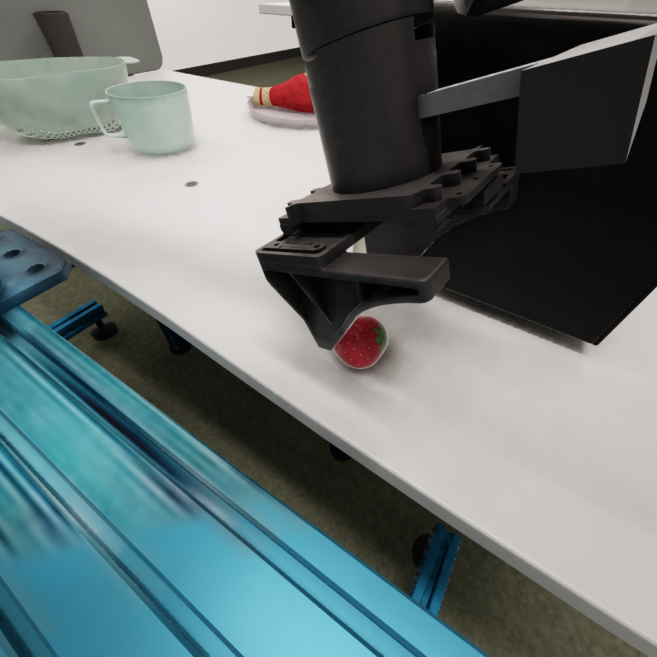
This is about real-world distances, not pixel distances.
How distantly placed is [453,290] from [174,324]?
26.2cm

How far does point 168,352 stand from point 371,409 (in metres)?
0.93

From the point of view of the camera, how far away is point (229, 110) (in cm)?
76.4

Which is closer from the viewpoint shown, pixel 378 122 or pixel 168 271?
pixel 378 122

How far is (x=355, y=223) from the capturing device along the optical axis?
17.2 cm

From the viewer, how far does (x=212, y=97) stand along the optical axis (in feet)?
2.77

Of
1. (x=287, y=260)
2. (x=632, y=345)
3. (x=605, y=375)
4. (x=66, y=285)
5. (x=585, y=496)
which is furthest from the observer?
(x=66, y=285)

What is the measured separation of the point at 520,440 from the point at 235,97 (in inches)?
39.30

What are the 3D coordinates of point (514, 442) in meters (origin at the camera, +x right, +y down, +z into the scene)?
(0.128, 0.079, 0.225)

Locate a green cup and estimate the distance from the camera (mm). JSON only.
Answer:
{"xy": [170, 124], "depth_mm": 535}

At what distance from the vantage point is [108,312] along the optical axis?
112.1 centimetres

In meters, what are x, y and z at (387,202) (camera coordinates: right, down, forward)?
(0.025, -0.053, 0.138)

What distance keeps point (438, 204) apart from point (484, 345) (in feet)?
0.63

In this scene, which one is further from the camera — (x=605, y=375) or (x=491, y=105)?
(x=605, y=375)

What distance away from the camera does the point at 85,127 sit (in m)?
0.61

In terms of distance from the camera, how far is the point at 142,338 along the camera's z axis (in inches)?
41.06

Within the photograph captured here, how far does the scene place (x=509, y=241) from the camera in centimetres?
25.3

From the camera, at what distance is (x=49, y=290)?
1.19 meters
